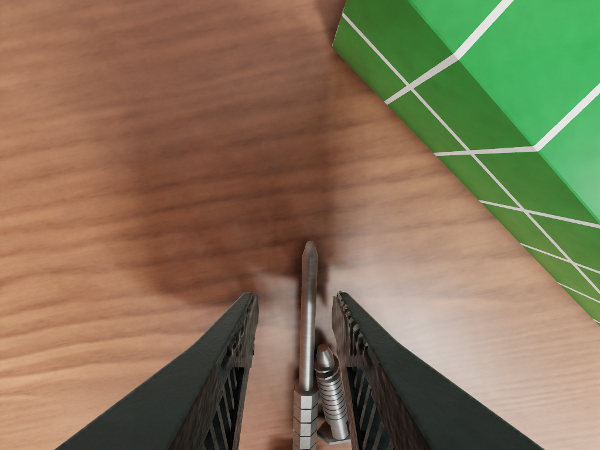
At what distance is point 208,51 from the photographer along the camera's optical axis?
87 millimetres

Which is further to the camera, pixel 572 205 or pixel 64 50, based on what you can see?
pixel 64 50

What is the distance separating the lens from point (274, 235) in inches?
4.03

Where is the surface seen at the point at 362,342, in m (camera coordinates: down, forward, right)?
(0.029, 0.063, 0.015)

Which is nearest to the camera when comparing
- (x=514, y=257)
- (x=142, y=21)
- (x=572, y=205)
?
(x=572, y=205)

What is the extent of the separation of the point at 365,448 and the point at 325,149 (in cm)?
8.9

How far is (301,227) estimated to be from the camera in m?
0.10

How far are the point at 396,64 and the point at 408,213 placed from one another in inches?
2.10

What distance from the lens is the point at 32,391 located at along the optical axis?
0.12 meters

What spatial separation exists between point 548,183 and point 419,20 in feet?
0.16

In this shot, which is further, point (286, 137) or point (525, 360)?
point (525, 360)

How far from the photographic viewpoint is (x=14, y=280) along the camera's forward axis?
0.345 feet

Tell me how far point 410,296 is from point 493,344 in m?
0.05

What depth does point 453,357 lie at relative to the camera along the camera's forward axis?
117mm

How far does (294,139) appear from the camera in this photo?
9.4 centimetres

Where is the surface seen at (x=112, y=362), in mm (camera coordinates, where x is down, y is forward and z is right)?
(61, 115, -84)

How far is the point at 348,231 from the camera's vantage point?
0.10 m
